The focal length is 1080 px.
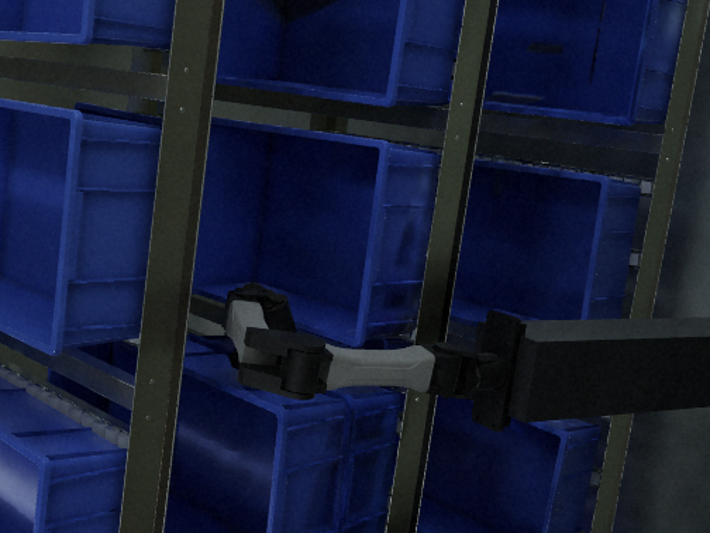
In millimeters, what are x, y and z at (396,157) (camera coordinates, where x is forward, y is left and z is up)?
(1923, -72, 192)

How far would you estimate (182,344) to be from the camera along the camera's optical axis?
5.728 ft

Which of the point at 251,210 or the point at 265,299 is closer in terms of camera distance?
the point at 265,299

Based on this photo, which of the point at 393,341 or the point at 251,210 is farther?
the point at 393,341

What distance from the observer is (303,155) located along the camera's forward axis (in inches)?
88.60

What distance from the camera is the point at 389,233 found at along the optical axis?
1949mm

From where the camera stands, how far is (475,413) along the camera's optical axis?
192.6 centimetres

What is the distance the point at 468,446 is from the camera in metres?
2.680

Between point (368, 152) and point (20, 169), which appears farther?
point (368, 152)

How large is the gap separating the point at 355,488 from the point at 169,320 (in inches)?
21.39

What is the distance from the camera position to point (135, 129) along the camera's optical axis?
63.91 inches

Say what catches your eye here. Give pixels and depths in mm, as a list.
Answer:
- blue bin [369,427]: 2028 mm

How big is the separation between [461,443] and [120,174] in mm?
1366

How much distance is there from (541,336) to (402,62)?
525 mm

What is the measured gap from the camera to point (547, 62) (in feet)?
8.249

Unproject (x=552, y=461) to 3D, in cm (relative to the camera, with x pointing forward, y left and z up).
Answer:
(252.9, -44.5, -44.3)

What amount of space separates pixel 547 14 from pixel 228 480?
125.7cm

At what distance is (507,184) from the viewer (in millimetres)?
2590
